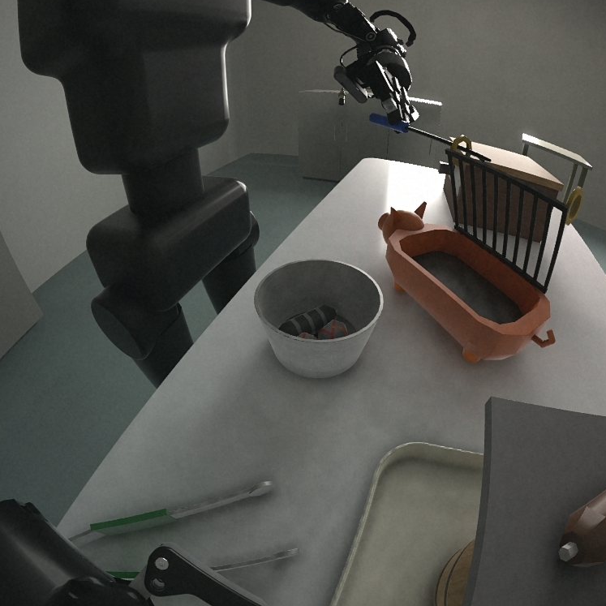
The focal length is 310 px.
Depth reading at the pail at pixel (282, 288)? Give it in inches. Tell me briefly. Somewhere near 12.2 inches.
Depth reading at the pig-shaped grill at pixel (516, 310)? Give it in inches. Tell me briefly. Somewhere near 11.7 inches.
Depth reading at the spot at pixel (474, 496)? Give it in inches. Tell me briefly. Somewhere near 7.1 inches.
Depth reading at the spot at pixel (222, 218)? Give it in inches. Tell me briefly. Somewhere near 18.5 inches.
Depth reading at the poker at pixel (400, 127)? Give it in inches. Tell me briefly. Somewhere near 14.6 inches.
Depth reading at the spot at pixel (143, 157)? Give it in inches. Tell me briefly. Somewhere near 11.9 inches.
